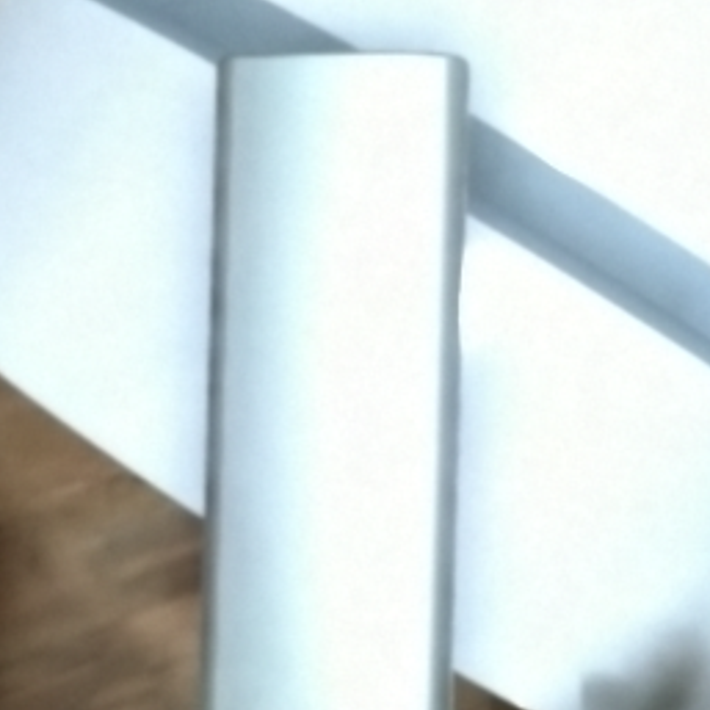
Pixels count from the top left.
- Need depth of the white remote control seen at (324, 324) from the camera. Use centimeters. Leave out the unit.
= 18.1
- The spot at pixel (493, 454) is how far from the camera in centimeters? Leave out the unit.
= 18.8
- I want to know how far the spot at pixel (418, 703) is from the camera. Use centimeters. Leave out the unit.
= 17.8
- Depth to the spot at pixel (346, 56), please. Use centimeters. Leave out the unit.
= 18.2
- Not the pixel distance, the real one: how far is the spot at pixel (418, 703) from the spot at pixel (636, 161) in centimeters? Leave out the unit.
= 7.2
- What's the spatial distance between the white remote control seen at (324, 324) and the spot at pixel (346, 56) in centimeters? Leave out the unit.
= 3.2
